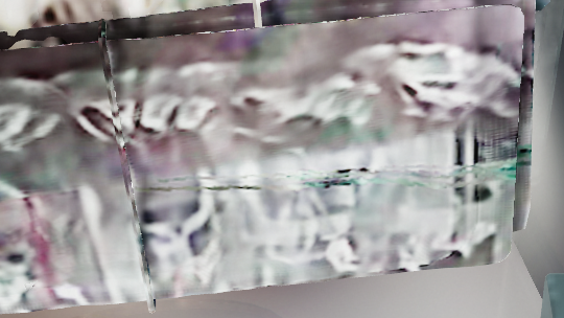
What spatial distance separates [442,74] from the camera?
0.197m

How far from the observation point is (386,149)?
0.677ft

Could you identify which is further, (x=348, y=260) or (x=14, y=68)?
(x=348, y=260)

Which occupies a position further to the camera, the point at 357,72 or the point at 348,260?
the point at 348,260

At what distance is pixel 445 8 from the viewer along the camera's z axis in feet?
0.637

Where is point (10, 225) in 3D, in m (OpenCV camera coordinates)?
(-0.044, 0.011, 0.209)

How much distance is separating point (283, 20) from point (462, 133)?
0.035 metres

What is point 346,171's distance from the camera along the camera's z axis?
0.208 meters

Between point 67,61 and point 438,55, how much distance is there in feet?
0.182

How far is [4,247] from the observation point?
211mm

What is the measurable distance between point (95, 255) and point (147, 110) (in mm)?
31

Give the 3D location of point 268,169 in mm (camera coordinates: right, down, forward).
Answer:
(-2, 2, 207)

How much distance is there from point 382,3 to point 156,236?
5.4cm

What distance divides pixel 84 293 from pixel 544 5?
0.091m

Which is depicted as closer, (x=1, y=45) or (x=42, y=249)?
(x=1, y=45)

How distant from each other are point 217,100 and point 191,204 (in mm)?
21

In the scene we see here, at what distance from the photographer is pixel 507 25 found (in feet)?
0.636

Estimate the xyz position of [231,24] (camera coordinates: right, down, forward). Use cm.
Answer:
(-0.8, -2.0, 19.3)

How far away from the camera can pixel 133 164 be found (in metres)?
0.204

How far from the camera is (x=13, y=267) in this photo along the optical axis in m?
0.213

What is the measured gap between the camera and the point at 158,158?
0.669 feet
